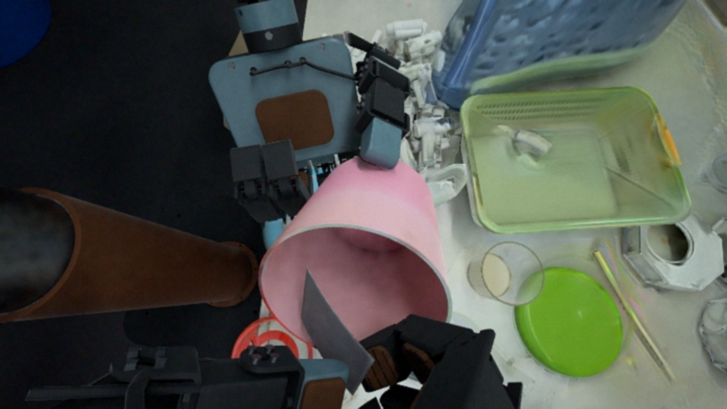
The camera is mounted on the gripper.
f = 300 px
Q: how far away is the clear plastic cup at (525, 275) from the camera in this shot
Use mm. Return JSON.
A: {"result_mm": 427}
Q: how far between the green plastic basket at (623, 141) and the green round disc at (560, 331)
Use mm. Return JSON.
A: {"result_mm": 316}
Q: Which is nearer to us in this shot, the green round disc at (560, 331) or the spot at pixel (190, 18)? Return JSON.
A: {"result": "green round disc at (560, 331)"}
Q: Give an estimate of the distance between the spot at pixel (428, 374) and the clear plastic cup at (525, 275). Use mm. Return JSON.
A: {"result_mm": 381}
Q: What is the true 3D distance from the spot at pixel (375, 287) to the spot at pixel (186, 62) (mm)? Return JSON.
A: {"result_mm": 1667}
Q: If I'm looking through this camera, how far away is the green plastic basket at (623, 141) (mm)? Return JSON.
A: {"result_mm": 482}
